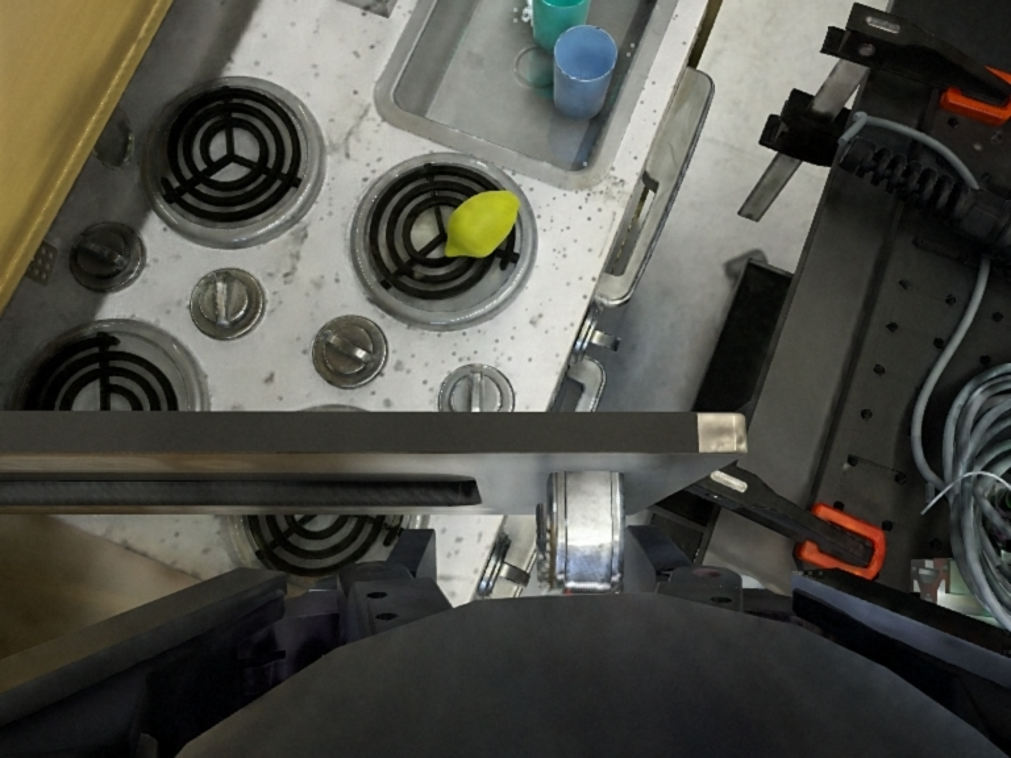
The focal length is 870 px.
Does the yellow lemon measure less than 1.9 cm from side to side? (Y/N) N
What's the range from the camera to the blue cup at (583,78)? 73 cm
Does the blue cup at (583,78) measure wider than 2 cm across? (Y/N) Y
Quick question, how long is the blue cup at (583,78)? 7 cm
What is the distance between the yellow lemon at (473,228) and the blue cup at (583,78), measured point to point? 23 cm
